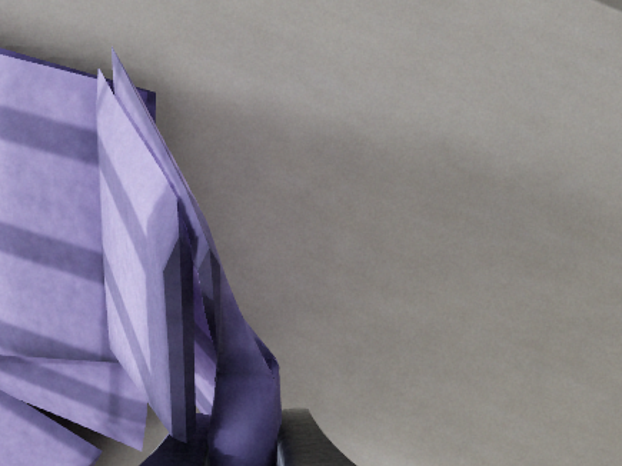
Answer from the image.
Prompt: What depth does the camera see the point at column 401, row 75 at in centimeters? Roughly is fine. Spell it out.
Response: twenty centimetres

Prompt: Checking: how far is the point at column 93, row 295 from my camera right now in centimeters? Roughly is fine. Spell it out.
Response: twenty-one centimetres

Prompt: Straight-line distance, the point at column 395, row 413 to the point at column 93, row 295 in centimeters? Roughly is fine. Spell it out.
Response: seven centimetres

